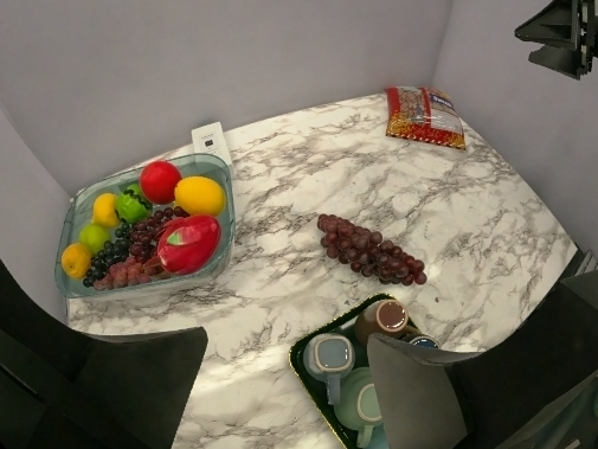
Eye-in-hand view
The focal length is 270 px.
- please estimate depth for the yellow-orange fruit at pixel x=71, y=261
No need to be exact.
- 0.34 meters
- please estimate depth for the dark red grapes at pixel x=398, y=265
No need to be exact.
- 0.38 meters
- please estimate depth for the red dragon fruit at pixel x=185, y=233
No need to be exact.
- 0.36 meters
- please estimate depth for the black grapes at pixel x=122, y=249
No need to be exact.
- 0.41 meters
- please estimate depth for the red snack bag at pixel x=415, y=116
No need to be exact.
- 0.58 meters
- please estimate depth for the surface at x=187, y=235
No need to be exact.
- 0.36 meters
